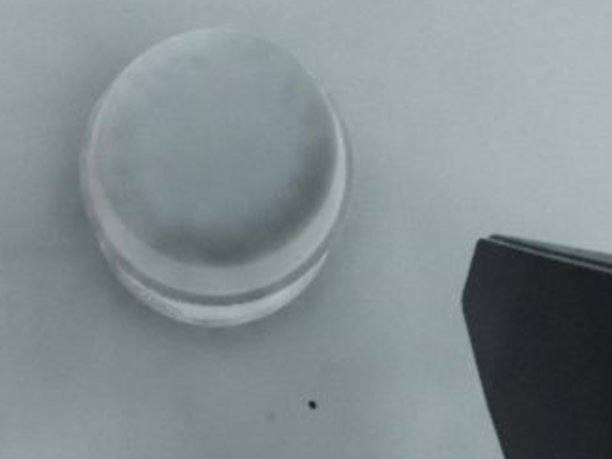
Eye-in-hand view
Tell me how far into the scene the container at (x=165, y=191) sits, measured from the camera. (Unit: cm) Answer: I'd say 10.3 centimetres.
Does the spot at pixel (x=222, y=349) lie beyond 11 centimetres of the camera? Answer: yes
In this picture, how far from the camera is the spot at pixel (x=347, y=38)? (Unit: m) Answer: About 0.181 metres.
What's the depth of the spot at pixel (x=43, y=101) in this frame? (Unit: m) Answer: Around 0.174 metres.
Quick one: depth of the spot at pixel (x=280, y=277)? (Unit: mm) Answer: About 123 millimetres.
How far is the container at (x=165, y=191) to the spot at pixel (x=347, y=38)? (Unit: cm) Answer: It's about 8.9 centimetres.
